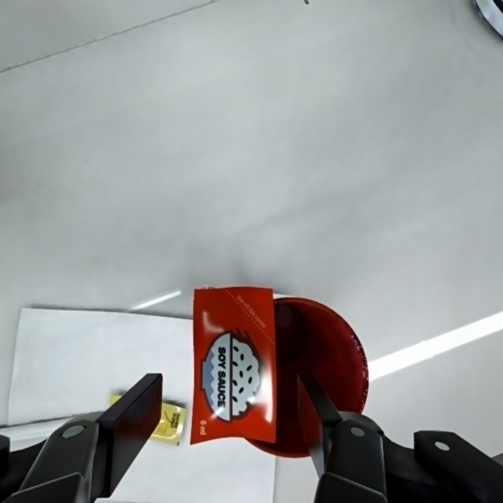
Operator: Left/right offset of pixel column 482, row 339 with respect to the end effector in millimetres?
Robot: right 261
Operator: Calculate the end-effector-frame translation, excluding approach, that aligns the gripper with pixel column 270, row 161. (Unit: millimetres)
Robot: right 32 and up 189
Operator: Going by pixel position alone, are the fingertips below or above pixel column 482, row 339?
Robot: below
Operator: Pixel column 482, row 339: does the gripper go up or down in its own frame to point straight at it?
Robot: down
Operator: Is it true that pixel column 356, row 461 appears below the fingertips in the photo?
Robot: yes
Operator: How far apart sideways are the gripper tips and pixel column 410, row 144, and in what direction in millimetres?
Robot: right 196
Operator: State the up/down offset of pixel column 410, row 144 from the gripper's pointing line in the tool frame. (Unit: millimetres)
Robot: up 210
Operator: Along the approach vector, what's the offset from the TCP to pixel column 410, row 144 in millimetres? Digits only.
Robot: 124
